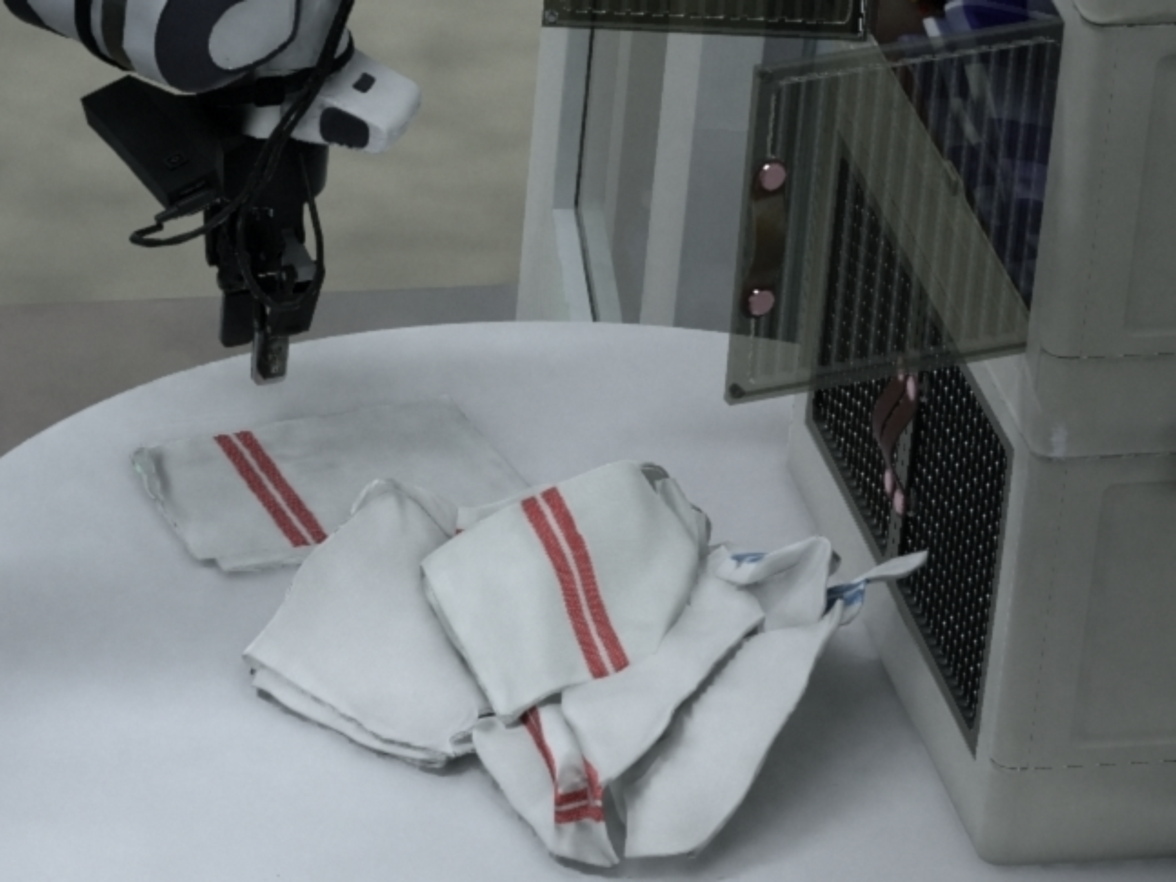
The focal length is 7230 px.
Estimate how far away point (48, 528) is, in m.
4.38
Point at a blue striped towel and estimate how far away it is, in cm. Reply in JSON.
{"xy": [782, 590], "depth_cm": 420.3}
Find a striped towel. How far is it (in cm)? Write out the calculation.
Pixel: (686, 770)
Edge pixels: (532, 827), (844, 602)
Apparent span = √((844 - 532)² + (827 - 602)²) = 385 px
True span ≈ 22.4 cm
Depth = focal length · true span / apparent span = 7230 · 22.4 / 385 = 420.7 cm
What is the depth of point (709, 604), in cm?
421.0
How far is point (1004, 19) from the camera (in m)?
4.26
